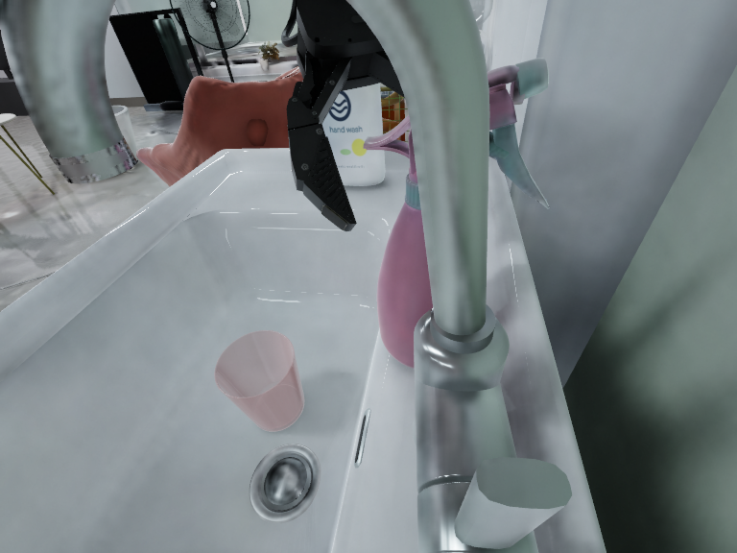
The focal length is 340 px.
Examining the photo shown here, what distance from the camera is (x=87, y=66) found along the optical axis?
0.100 metres

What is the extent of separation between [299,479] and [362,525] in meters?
0.165

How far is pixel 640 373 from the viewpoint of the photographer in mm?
318

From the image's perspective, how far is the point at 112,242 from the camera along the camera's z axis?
17.13 inches

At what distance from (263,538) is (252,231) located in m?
0.375

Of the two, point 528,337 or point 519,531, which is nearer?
point 519,531

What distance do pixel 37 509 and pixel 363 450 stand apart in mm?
302

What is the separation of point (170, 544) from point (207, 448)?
0.276 ft

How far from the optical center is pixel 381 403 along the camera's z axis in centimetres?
25.6

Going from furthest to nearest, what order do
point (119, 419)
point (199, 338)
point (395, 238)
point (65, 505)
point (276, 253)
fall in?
1. point (276, 253)
2. point (199, 338)
3. point (119, 419)
4. point (65, 505)
5. point (395, 238)

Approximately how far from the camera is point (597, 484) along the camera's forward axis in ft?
1.237

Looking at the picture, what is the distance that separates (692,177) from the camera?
10.85 inches

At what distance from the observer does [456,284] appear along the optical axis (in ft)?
0.418

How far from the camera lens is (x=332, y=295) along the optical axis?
0.509 meters

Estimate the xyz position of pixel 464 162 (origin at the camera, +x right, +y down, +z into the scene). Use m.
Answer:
(0.028, -0.033, 0.097)

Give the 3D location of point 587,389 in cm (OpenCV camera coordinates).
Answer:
(27.4, 14.1, 42.6)

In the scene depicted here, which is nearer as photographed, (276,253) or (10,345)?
(10,345)
